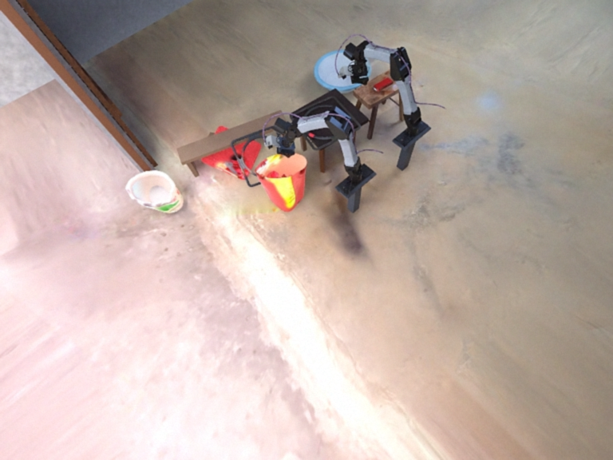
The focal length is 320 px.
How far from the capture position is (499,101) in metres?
2.341

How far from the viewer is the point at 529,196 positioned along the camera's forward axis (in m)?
2.002

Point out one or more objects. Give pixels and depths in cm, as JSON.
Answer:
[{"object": "wooden stool", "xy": [365, 96], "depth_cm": 205.4}, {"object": "white container", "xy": [149, 195], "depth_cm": 221.8}]

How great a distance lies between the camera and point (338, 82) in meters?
2.535

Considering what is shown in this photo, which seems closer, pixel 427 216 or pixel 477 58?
pixel 427 216

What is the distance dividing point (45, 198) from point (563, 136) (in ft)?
11.783

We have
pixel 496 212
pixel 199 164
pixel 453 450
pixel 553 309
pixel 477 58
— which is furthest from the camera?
pixel 477 58

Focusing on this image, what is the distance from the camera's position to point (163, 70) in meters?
2.779

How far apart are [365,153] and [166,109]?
161.3 centimetres

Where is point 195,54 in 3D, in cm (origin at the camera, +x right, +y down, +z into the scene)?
(-97.6, -153.6, 283.4)

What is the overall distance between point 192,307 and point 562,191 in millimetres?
2352

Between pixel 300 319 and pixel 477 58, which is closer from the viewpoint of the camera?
pixel 300 319

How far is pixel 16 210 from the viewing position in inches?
88.69

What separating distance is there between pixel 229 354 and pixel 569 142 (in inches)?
99.70

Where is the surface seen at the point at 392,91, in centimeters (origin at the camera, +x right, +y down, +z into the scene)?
(54.5, -87.9, 205.3)

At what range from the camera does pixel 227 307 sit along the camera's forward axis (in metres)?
1.880

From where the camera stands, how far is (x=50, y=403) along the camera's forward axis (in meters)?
1.714

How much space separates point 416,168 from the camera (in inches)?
84.83
